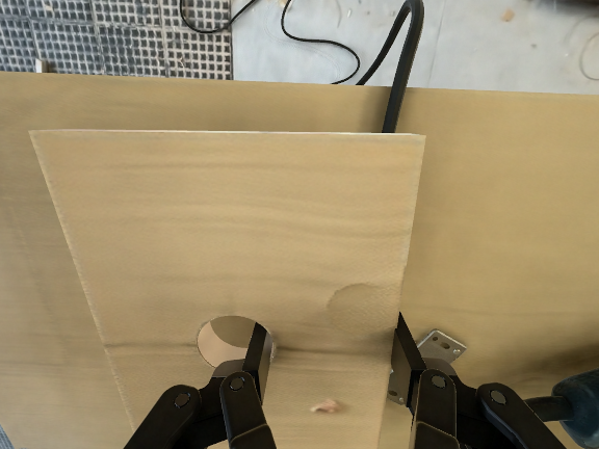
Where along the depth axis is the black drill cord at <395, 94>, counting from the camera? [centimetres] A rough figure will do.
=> The black drill cord at <395, 94> lies at roughly 14 cm from the camera.
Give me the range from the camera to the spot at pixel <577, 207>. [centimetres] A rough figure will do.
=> As far as I can tell, the spot at pixel <577, 207> is 16 cm from the camera.
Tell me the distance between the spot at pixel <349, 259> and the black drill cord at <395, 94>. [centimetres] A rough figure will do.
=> A straight line from the spot at pixel <349, 259> to the black drill cord at <395, 94> would be 9 cm long.
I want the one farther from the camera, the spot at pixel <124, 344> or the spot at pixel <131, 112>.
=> Of the two, the spot at pixel <124, 344> and the spot at pixel <131, 112>, the farther is the spot at pixel <131, 112>.
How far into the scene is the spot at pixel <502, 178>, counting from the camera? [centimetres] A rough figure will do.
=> The depth of the spot at pixel <502, 178> is 16 cm.
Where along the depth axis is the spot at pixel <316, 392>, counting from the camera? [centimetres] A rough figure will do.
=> The spot at pixel <316, 392> lies at roughly 14 cm from the camera.
